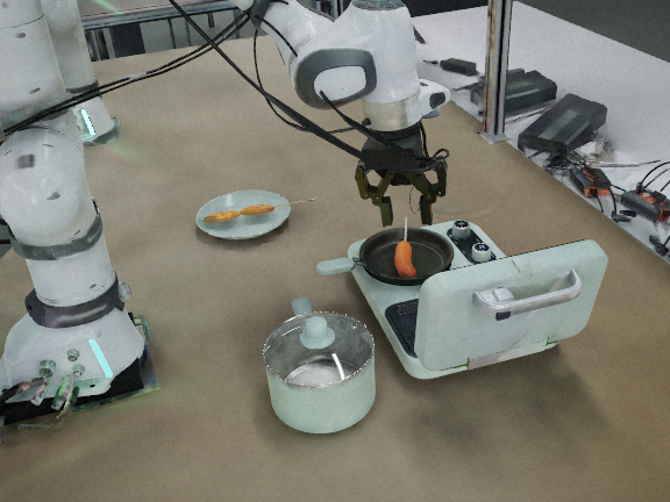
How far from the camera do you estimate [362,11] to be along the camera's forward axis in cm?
90.0

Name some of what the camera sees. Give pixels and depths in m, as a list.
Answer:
- light green cooking pot (320, 400): 0.932 m
- clear pot lid (334, 346): 0.957 m
- light green multifunctional cooker (486, 293): 0.864 m
- orange sausage skewer (405, 263): 1.178 m
- power supply (575, 127): 1.696 m

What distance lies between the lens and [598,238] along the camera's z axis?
1338 millimetres

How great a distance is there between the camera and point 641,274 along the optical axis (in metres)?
1.232

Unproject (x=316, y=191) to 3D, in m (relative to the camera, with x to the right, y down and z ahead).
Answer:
(-0.041, -0.136, 1.576)

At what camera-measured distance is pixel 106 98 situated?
86.01 inches

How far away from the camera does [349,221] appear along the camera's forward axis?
1.454m

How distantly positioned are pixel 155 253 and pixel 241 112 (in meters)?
0.743

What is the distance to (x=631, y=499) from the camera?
851 mm

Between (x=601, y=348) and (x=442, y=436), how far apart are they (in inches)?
12.38

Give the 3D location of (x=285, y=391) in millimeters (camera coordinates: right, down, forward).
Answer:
(-67, 190, 943)

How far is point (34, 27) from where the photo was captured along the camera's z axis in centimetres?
81.3

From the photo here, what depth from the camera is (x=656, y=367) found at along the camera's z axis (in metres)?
1.036

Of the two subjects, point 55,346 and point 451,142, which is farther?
point 451,142

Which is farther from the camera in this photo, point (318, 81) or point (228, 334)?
point (228, 334)

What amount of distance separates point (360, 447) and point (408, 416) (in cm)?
8.9

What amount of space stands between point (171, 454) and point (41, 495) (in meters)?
0.171

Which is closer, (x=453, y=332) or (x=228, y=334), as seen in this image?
(x=453, y=332)
